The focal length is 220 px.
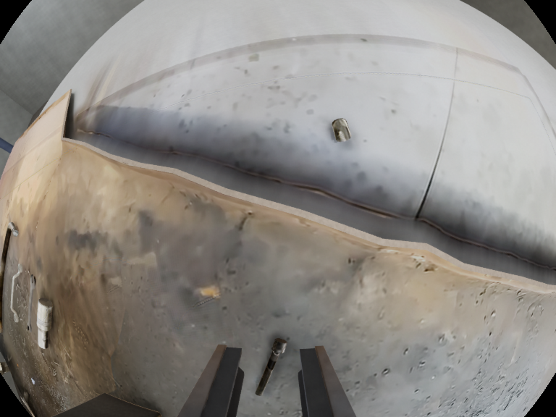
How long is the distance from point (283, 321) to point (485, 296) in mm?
176

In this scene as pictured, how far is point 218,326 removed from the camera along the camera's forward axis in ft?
0.478

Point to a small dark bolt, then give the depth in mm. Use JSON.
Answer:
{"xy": [277, 348], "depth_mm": 130}

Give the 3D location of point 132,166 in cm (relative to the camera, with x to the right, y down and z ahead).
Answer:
(-13.3, -3.8, 17.2)

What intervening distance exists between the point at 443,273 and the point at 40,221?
50.4 cm

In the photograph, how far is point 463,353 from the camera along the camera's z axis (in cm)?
11.1

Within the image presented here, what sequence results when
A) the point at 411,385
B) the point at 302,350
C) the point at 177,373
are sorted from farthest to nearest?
1. the point at 177,373
2. the point at 411,385
3. the point at 302,350

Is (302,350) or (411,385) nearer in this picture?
(302,350)

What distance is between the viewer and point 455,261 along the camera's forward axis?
0.117 m

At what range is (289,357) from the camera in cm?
13.4

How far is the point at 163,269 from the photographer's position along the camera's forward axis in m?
0.162

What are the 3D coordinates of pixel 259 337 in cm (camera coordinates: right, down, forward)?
(-1.3, 9.2, 14.0)

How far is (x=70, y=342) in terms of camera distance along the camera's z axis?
5.88 inches

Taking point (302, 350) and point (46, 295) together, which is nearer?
point (302, 350)

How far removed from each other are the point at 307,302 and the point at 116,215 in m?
0.196

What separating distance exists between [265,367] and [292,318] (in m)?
0.044

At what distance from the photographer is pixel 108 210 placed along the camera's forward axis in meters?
0.187

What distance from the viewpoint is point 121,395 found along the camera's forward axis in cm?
12.9
